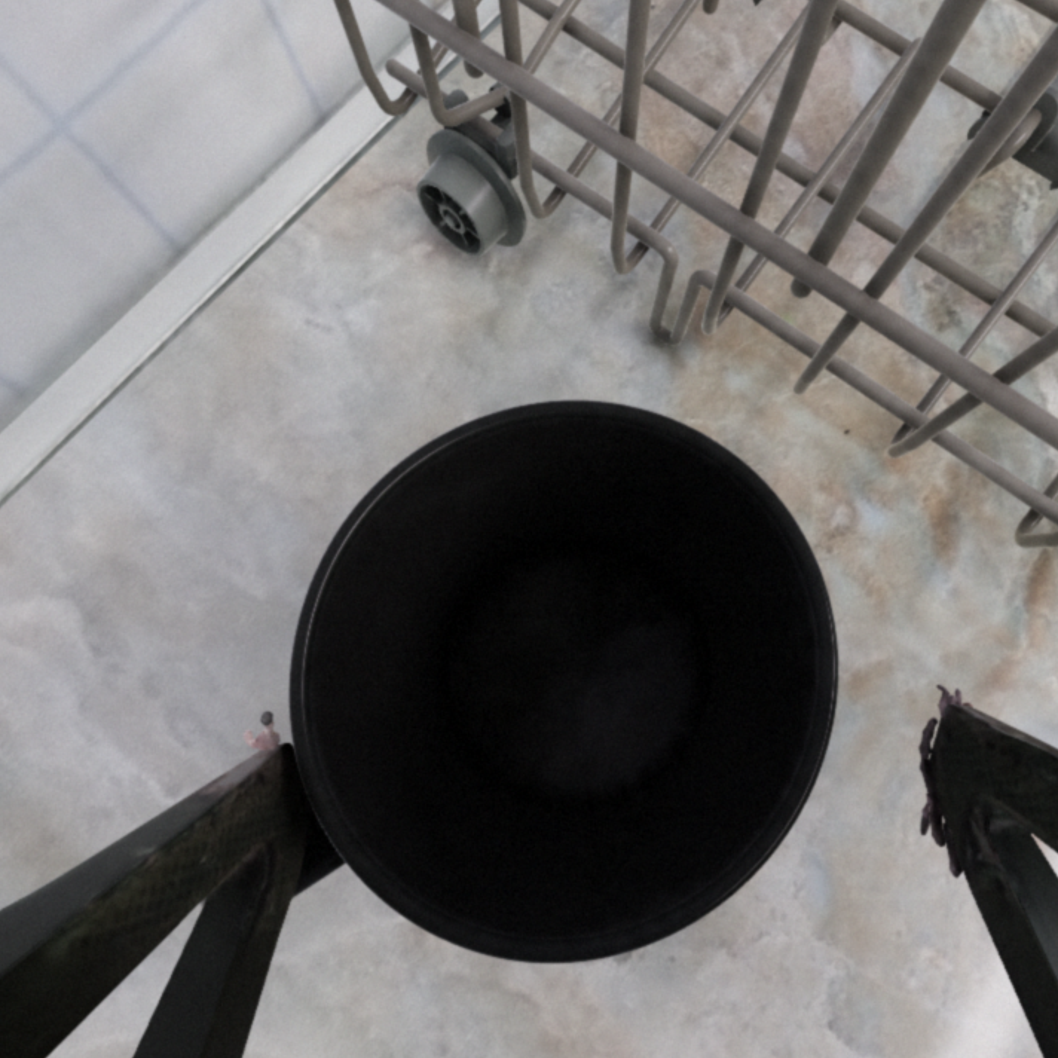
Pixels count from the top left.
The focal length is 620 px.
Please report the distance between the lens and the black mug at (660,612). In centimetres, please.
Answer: Roughly 17.9 cm from the viewpoint.
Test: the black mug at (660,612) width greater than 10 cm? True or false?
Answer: false
